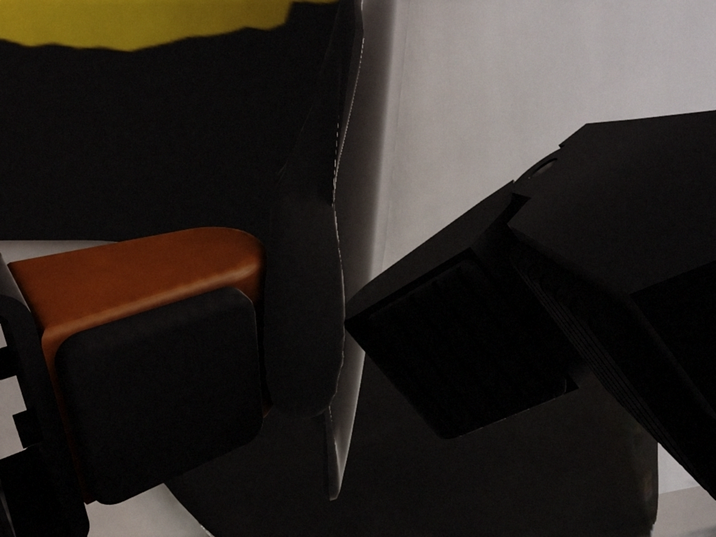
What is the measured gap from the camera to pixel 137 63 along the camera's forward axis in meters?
0.206

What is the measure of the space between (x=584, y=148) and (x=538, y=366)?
0.026 metres

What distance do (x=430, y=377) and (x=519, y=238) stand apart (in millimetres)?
24

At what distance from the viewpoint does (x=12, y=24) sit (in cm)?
19.5

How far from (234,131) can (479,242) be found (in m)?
0.167

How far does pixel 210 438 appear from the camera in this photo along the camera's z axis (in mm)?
74

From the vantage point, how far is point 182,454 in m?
0.073

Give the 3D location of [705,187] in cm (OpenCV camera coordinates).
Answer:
(2.4, -0.6, 4.2)

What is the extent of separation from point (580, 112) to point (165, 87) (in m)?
0.154

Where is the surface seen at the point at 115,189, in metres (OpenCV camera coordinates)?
(-0.090, -0.029, 0.229)

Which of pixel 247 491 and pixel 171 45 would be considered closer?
pixel 171 45

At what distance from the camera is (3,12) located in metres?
0.193

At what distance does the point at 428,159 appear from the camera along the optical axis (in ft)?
0.793

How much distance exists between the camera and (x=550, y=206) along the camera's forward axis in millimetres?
61

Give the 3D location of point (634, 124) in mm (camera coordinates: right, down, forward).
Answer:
(29, -15, 65)

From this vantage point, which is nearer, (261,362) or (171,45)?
(261,362)

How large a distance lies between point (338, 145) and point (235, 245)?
0.059 feet

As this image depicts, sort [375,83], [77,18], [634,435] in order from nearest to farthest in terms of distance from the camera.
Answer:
[375,83] < [77,18] < [634,435]

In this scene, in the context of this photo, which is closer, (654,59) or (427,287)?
(427,287)

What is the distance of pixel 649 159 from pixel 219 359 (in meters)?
0.049

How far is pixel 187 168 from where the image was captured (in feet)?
0.748

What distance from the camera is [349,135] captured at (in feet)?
0.322

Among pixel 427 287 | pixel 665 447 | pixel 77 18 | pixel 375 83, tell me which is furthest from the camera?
pixel 77 18
